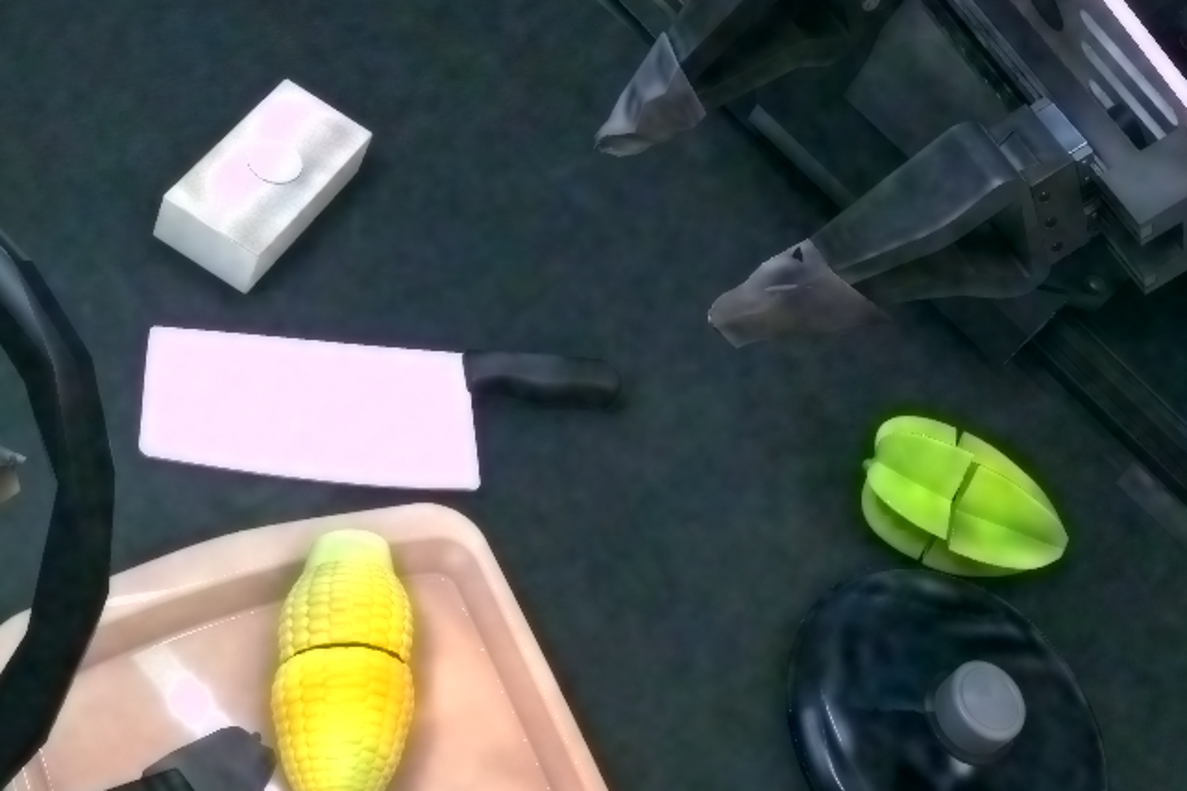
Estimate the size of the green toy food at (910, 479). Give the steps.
Real size ≈ 4.6 cm
Endpoints: (889, 544), (931, 419)
Size in the image = sqrt((931 - 889)^2 + (544 - 419)^2) = 132 px
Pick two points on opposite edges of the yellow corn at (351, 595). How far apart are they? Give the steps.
Real size ≈ 3.3 cm
Endpoints: (286, 597), (408, 595)
Size in the image = sqrt((408 - 286)^2 + (597 - 595)^2) = 122 px
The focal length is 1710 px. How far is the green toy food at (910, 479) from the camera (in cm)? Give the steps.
Depth = focal length * real size / size in the image = 1710 * 4.6 / 132 = 59.6 cm
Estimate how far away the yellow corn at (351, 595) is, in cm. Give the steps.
Depth = focal length * real size / size in the image = 1710 * 3.3 / 122 = 46.3 cm
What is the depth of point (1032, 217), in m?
0.391
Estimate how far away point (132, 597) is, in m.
0.463
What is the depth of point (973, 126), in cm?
38.6
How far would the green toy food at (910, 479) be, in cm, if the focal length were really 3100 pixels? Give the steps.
Depth = focal length * real size / size in the image = 3100 * 4.6 / 132 = 108.0 cm
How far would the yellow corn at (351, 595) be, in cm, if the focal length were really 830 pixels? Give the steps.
Depth = focal length * real size / size in the image = 830 * 3.3 / 122 = 22.5 cm
